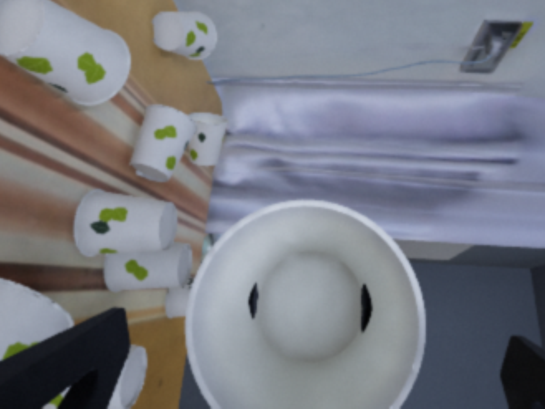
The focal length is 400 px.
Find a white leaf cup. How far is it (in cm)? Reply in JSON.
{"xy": [67, 58], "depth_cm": 30.6}
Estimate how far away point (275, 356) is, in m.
0.181
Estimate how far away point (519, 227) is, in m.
0.839
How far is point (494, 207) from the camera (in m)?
0.833
